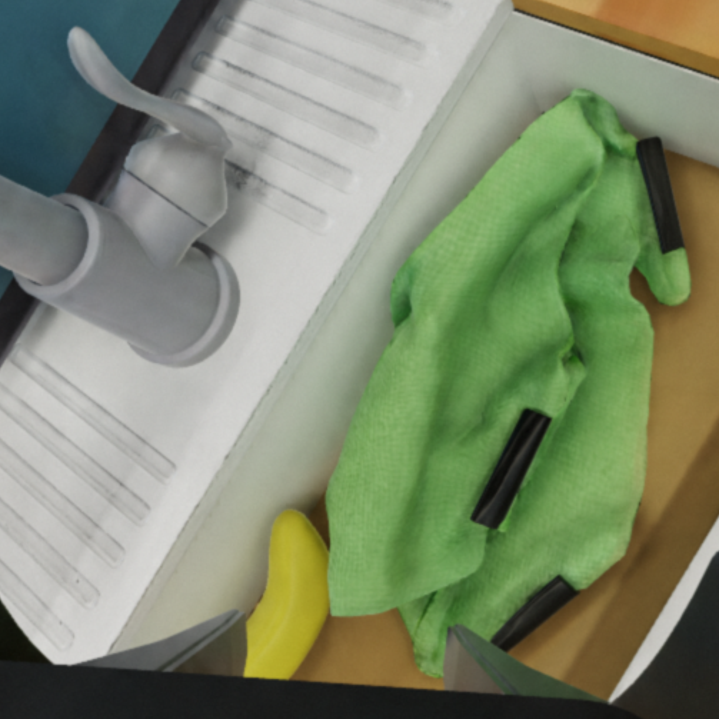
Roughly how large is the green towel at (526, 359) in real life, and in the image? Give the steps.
Actual size ≈ 24.5 cm
Edges: (427, 674), (608, 102)
Apparent size = √((608 - 427)² + (674 - 102)²) = 600 px
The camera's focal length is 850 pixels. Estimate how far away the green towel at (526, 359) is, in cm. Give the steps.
Distance from the camera = focal length · actual size / apparent size = 850 · 24.5 / 600 = 34.7 cm
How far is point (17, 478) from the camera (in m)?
0.347
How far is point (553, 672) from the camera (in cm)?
32.8
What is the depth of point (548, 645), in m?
0.331
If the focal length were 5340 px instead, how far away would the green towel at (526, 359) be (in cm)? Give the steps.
Distance from the camera = focal length · actual size / apparent size = 5340 · 24.5 / 600 = 218.1 cm
